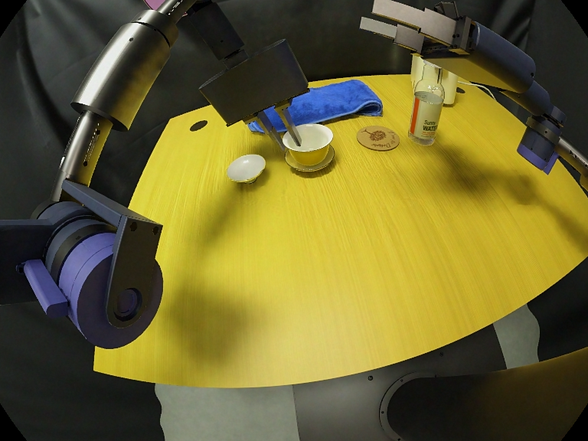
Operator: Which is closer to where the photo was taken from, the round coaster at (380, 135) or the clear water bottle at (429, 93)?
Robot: The clear water bottle
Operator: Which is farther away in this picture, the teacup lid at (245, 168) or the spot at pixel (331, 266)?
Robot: The teacup lid at (245, 168)
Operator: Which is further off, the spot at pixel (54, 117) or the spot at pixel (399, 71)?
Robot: The spot at pixel (399, 71)
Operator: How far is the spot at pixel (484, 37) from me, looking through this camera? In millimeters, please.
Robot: 120 mm
